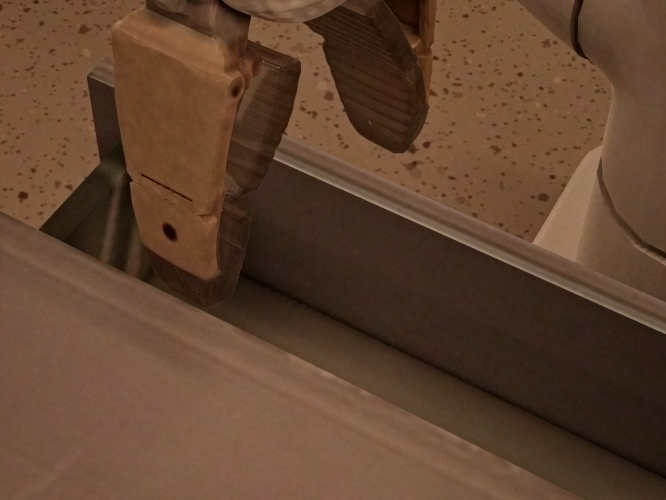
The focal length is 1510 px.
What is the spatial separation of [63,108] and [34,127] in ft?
0.148

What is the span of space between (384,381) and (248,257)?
109 millimetres

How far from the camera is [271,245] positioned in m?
0.861

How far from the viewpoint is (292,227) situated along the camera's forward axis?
0.837 meters

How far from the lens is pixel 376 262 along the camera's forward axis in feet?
2.684

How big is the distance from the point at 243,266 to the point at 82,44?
3.638ft

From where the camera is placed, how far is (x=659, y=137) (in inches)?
32.31

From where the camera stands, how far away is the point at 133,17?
0.426m

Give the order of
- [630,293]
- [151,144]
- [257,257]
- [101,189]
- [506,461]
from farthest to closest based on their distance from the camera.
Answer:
[257,257], [101,189], [630,293], [506,461], [151,144]

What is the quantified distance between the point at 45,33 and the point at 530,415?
1.262m

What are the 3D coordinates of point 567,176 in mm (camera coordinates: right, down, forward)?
(279, -87, 1800)

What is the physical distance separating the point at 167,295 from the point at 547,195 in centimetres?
122.6

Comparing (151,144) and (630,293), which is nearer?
(151,144)

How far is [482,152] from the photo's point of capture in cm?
182.3

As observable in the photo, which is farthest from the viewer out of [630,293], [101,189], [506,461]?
[101,189]

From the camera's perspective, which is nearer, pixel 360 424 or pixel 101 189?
pixel 360 424

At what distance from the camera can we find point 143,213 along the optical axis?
0.458 metres

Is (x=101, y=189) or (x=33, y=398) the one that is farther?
(x=101, y=189)

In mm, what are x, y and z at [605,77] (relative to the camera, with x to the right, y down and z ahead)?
(344, -218, 1905)

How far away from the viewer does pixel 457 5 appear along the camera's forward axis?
198.6cm

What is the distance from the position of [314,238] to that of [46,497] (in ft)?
1.049

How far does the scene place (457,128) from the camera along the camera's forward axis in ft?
6.062

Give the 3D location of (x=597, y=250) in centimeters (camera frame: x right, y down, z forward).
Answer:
(16.3, 0.0, 93.1)
